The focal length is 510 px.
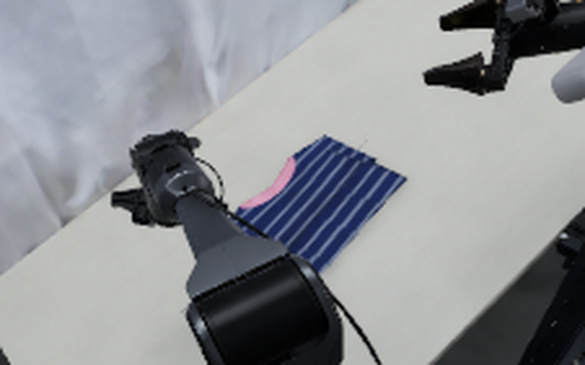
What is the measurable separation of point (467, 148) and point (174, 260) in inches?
22.67

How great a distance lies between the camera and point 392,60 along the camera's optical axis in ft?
4.224

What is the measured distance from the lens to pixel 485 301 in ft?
2.836

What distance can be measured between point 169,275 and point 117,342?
159mm

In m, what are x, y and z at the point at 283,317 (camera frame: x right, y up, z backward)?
(-0.009, -0.092, -0.353)

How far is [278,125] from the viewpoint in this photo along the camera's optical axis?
1.186 m

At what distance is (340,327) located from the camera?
14.16 inches

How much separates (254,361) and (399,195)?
703mm

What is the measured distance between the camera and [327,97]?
1231 mm

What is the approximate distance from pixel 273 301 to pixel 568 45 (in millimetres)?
539

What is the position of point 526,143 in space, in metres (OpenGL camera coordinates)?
(0.386, 0.059, -1.075)

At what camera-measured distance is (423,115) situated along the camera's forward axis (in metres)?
1.155

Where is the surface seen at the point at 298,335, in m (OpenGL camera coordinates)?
(0.001, -0.106, -0.359)

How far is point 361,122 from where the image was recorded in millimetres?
1161

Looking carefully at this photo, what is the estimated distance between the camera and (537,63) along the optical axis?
1219 mm

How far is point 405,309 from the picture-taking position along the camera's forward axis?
2.828ft

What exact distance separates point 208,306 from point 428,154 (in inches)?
31.27
